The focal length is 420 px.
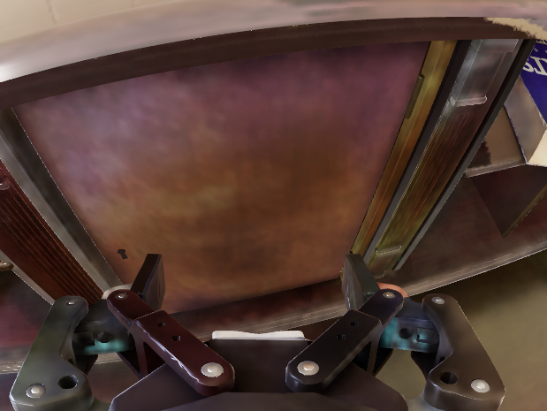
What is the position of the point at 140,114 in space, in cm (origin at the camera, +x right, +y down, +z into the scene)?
(-4.5, -3.1, 13.8)

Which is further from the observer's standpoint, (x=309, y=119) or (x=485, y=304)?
(x=485, y=304)

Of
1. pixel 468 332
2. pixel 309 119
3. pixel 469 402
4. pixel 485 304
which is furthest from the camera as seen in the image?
pixel 485 304

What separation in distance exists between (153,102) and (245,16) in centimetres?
5.0

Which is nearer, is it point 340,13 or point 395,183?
point 340,13

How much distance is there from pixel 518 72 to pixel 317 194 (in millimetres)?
114

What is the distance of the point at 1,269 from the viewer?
0.183 metres

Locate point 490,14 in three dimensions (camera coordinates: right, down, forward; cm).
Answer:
(7.1, -6.1, 11.5)

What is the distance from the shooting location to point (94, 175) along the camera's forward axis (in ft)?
0.516

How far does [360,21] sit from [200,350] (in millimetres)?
103

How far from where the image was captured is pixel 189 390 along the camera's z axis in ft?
0.351

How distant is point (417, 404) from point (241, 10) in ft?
0.392

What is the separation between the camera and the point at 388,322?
0.141m

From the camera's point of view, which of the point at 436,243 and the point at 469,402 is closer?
the point at 469,402

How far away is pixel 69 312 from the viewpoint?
0.133 meters

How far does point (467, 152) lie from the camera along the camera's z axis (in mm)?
206

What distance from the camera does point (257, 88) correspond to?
143 millimetres

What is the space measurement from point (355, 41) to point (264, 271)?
18.5 centimetres

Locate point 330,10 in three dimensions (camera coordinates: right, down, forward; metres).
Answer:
(0.016, -0.052, 0.105)

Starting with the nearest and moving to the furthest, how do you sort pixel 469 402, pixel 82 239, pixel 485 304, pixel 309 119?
pixel 469 402, pixel 309 119, pixel 82 239, pixel 485 304

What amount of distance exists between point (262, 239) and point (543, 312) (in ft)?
0.887

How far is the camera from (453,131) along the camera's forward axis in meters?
0.186

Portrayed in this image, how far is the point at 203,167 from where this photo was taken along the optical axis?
0.563 feet
